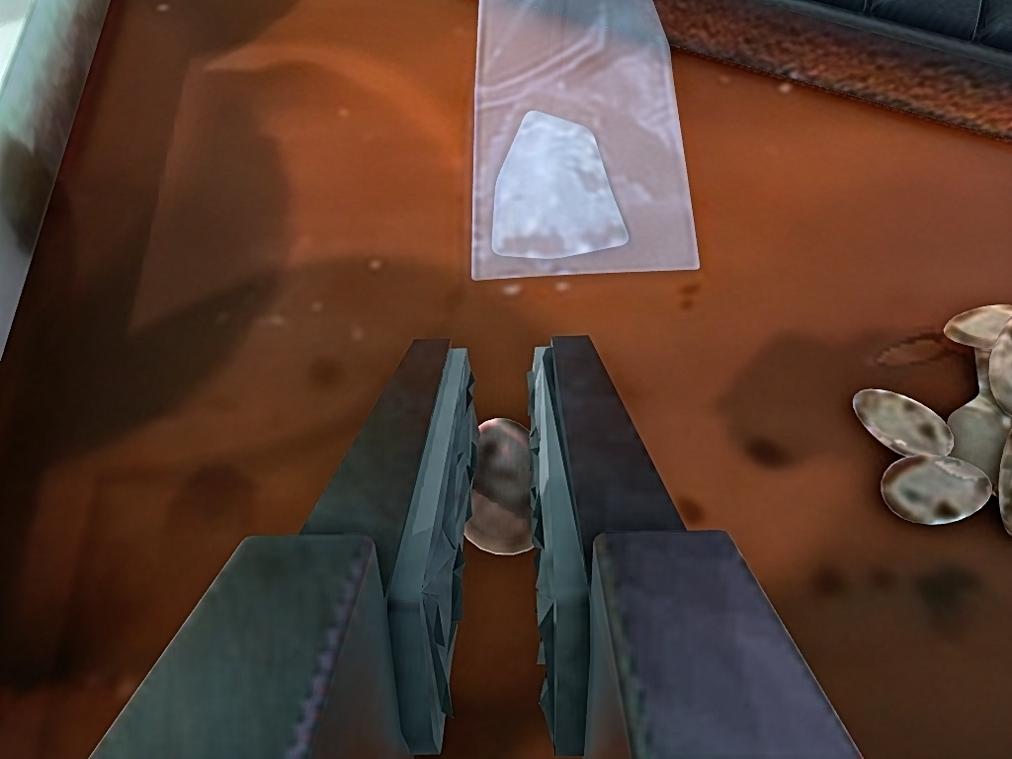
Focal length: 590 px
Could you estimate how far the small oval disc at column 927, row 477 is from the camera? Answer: I'd estimate 0.11 m.
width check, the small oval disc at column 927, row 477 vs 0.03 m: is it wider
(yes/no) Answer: No.
